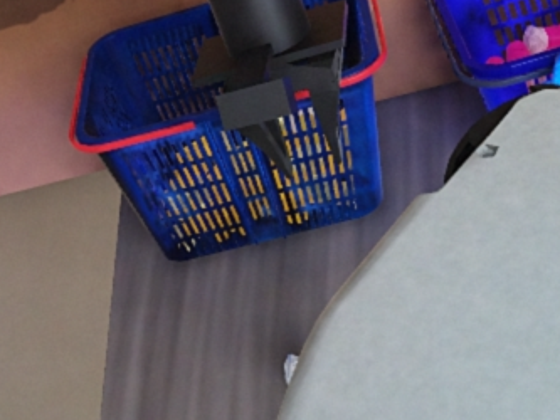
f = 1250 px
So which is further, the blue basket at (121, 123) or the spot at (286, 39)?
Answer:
The blue basket at (121, 123).
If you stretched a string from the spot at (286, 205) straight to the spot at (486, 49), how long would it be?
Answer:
8.8in.
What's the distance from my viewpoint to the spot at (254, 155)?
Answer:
39.1in.
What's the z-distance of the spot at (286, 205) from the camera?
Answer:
41.6in.
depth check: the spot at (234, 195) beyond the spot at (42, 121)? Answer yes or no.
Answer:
No.
